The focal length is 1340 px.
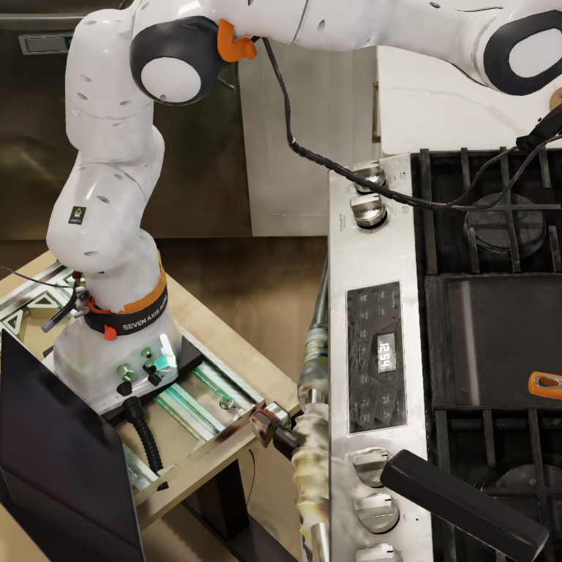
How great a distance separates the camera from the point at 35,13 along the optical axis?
2.578 metres

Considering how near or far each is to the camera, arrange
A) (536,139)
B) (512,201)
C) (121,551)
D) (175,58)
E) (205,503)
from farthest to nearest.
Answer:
(205,503), (512,201), (121,551), (536,139), (175,58)

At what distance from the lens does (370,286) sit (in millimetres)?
1953

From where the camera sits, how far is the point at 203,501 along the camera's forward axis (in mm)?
2549

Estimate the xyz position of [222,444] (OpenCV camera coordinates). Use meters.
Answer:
(-0.087, 0.246, 2.012)

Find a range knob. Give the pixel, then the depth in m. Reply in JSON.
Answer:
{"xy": [377, 508], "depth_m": 1.677}

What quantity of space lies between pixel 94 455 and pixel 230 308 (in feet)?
4.209

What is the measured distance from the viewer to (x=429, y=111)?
85.32 inches

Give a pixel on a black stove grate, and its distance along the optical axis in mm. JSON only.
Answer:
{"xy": [514, 257], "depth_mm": 1927}

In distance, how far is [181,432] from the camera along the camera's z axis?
2030 millimetres

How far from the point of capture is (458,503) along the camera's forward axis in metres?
1.342

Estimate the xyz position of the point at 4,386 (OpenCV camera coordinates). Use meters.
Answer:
(-0.395, 0.151, 1.915)

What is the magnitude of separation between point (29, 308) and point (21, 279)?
9.7 centimetres

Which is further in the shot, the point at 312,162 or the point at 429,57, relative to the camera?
the point at 312,162

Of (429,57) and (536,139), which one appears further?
(429,57)

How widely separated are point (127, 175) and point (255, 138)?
1050 mm

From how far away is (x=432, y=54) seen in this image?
164.3 centimetres

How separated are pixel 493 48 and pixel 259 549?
1.320 m

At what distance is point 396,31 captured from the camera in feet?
5.294
